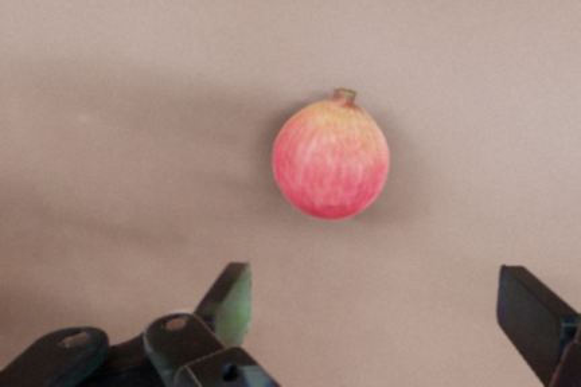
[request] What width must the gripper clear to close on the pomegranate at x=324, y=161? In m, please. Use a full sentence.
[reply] A gripper closing on the pomegranate at x=324, y=161 needs an opening of about 0.073 m.
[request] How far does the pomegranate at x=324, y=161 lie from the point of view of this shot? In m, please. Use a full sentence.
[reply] Relative to the camera, the pomegranate at x=324, y=161 sits at a depth of 0.220 m.
